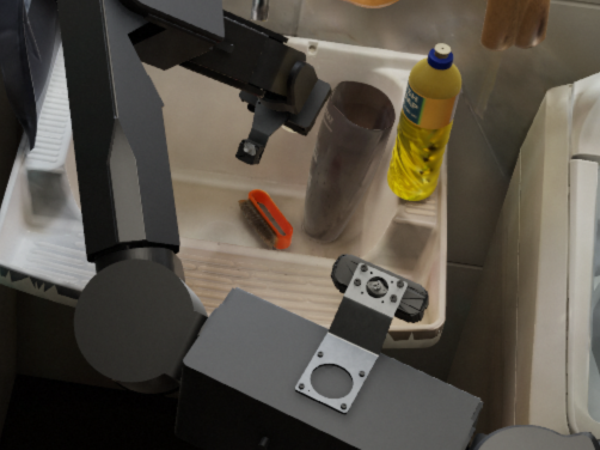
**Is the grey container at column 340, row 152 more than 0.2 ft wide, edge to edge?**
yes

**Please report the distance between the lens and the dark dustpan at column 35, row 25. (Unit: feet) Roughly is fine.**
7 ft

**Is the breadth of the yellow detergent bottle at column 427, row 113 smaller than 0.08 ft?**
no

